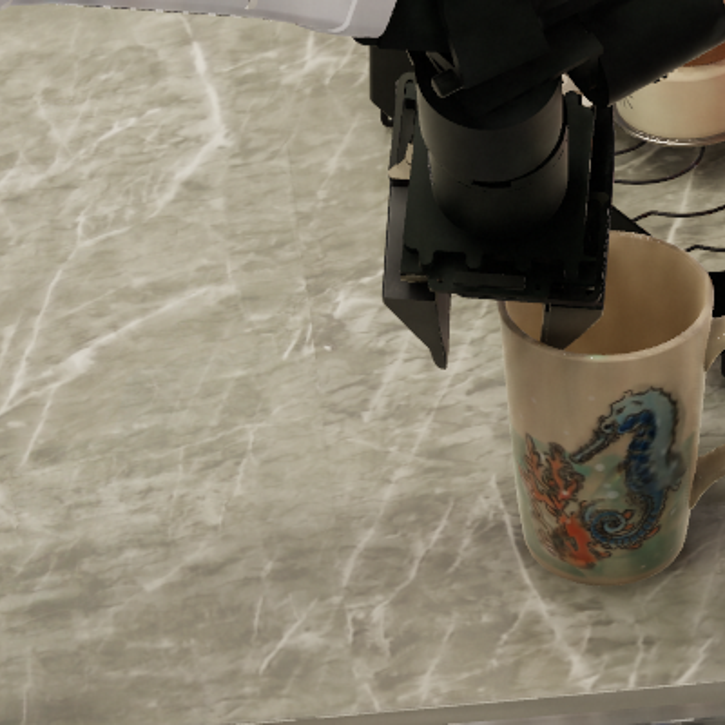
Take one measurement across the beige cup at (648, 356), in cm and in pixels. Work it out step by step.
True span ≈ 14.9 cm
Endpoints: (636, 233), (669, 563)
Span in pixels = √((669 − 636)² + (563 − 233)²) = 332 px
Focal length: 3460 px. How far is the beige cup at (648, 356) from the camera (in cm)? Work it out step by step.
Depth = focal length × true span / span in pixels = 3460 × 14.9 / 332 = 155.3 cm
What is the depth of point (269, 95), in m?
1.871
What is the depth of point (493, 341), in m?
1.691
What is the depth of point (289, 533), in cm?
159.1
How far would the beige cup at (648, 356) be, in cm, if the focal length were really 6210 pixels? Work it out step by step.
Depth = focal length × true span / span in pixels = 6210 × 14.9 / 332 = 278.7 cm
